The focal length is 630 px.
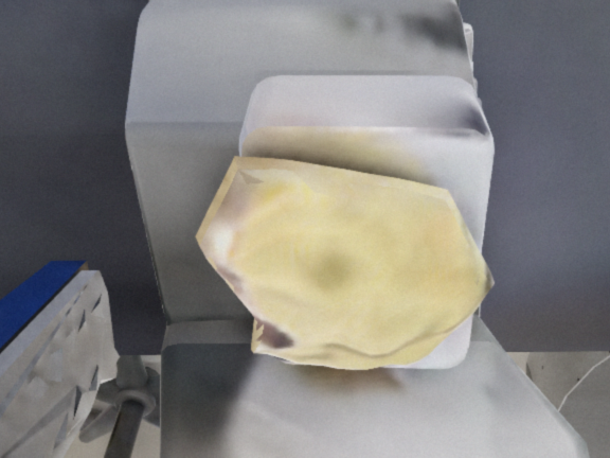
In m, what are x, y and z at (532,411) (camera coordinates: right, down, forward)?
(0.041, 0.033, 0.111)

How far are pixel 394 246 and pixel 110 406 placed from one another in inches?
53.26

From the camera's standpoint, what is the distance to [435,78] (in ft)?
0.319

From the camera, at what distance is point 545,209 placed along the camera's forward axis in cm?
15.8

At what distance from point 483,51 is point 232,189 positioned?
80mm

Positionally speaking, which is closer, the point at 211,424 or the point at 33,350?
the point at 33,350

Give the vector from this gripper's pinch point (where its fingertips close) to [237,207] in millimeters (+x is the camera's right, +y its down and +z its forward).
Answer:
(-17, -14, 7)

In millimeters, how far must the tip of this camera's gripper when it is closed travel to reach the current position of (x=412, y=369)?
41

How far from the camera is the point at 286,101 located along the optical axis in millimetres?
92

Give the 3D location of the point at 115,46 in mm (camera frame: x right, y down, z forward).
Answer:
(-42, -40, 139)

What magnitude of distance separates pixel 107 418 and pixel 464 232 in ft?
4.505

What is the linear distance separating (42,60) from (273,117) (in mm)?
80

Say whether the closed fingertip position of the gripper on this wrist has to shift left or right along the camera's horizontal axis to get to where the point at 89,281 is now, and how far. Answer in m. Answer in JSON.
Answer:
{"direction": "left", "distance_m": 0.032}

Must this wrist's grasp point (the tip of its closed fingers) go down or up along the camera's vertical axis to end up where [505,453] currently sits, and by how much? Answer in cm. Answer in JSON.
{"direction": "down", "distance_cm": 2.9}

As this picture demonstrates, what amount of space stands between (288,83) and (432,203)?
0.101 ft

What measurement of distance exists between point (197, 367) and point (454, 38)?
7.6 centimetres

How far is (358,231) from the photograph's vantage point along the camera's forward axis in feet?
0.272

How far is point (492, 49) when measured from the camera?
0.443ft

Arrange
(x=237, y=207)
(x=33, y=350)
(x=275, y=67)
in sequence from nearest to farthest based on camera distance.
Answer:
1. (x=33, y=350)
2. (x=237, y=207)
3. (x=275, y=67)

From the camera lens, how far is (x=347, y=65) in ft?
0.356

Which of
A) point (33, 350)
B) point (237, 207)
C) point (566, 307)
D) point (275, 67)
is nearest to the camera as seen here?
point (33, 350)

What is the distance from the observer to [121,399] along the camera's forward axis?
1265 mm

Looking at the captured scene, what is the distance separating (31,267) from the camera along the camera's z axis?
7.02 inches

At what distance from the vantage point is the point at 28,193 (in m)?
0.164

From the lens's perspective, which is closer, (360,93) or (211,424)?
(360,93)

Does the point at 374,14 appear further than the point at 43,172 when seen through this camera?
No

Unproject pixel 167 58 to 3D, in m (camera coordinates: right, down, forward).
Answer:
(-0.024, -0.030, 0.111)
